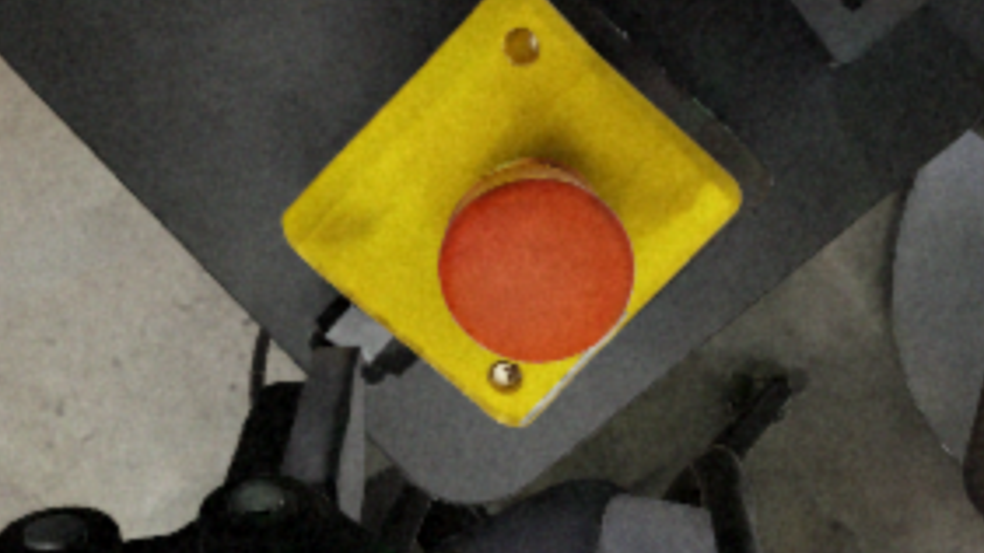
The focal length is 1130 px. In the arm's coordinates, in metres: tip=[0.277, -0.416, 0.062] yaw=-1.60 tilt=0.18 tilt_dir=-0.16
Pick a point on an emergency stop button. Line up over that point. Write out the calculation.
Emergency stop button: at (565, 285)
Where the gripper would land: (603, 309)
Offset right in the picture ≈ -0.007 m
Offset up in the picture ≈ 0.005 m
Picture right, in the arm's axes = (cos(yaw), sin(yaw)) = (cos(-1.60), sin(-1.60)) = (-0.029, -1.000)
Picture up, in the arm's axes = (-sin(yaw), cos(yaw)) = (1.000, -0.029)
Move = offset right × picture right + offset up × picture up = -0.007 × (-0.029, -1.000) + 0.005 × (1.000, -0.029) = (0.005, 0.007) m
New position = tip + move = (0.277, -0.416) + (0.005, 0.007) = (0.282, -0.409) m
Distance to move = √(0.005² + 0.007²) = 0.009 m
Lined up before the move (within 0.02 m)? 0.009 < 0.02, so yes
